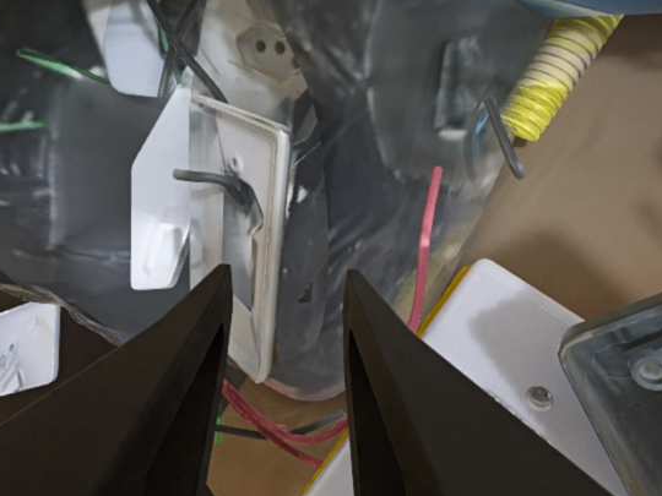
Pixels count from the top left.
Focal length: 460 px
The white cover plate at pixel (212,123) has a depth from the camera of 18.8cm.
Of the pair the white blank plate at pixel (37,331) and the spot at (156,352), the one farther out is the white blank plate at pixel (37,331).
The distance from the camera to the red wire at pixel (422,277) is 14.3cm.
